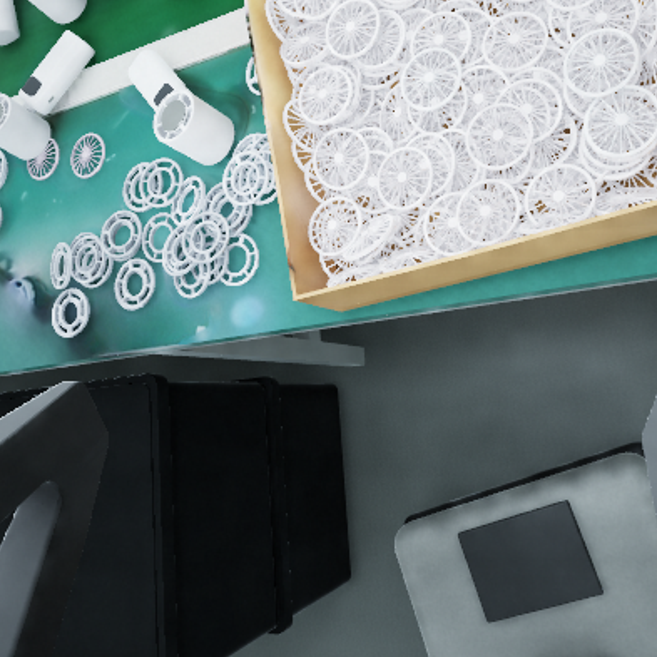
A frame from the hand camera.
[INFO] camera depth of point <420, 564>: 105.7 centimeters
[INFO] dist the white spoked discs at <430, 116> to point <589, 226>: 17.3 centimeters
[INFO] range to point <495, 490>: 109.4 centimeters
